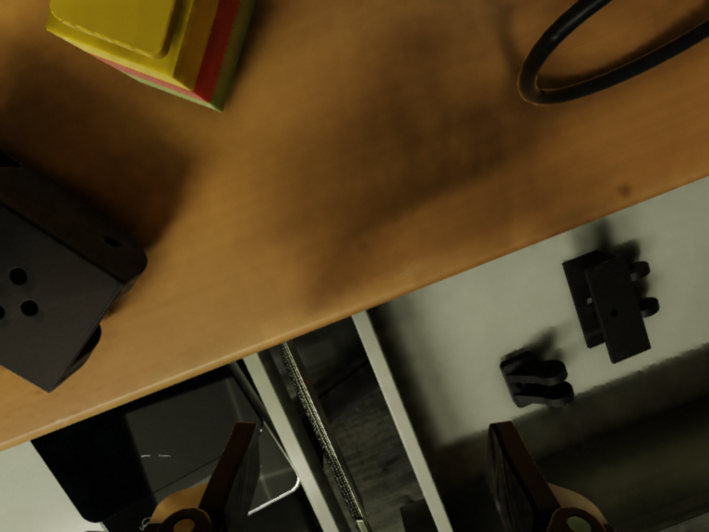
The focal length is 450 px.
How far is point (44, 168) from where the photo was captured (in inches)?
6.71

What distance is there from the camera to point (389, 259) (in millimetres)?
186

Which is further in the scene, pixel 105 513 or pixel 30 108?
pixel 105 513

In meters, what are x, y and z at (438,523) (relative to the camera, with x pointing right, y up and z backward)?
(0.061, -0.186, -0.324)

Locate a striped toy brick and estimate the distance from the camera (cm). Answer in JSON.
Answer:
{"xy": [218, 44], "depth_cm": 14.0}

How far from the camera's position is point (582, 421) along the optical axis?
38.2 centimetres

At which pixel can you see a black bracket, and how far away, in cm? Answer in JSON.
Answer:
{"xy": [610, 287], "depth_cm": 32.4}

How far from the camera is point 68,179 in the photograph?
172 millimetres

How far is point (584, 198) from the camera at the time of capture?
188 millimetres

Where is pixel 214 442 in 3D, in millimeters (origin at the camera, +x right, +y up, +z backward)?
(-94, -119, -302)

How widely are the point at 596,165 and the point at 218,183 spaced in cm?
15.4

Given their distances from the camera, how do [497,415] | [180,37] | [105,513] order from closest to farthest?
[180,37]
[105,513]
[497,415]

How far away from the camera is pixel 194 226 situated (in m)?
0.178

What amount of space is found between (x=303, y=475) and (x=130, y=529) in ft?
0.453

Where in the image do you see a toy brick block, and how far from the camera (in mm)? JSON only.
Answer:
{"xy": [226, 69], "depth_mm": 157}

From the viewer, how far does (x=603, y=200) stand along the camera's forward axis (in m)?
0.188

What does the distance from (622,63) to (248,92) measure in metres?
0.148

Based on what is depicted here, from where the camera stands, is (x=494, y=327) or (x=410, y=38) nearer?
(x=410, y=38)

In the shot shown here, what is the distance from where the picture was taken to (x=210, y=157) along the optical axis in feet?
0.571

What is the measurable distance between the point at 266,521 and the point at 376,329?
16.8 centimetres

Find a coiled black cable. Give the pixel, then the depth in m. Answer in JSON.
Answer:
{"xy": [540, 53], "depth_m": 0.136}
